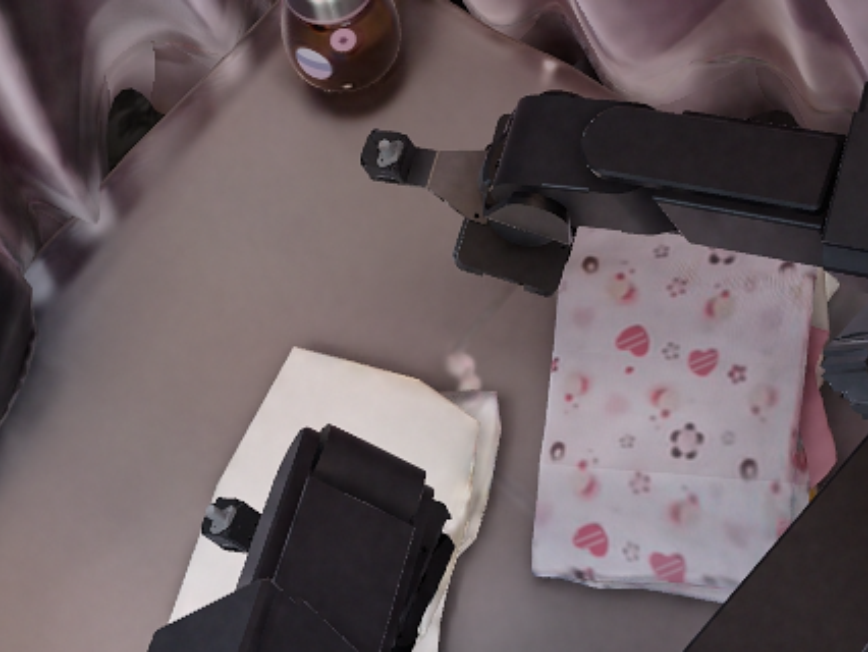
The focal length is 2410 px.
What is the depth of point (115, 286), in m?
1.696
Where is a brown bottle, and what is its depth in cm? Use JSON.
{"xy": [371, 41], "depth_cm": 168.5}
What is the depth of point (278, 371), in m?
1.654
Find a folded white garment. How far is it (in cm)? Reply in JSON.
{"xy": [483, 473], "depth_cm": 159.4}
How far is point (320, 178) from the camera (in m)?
1.712
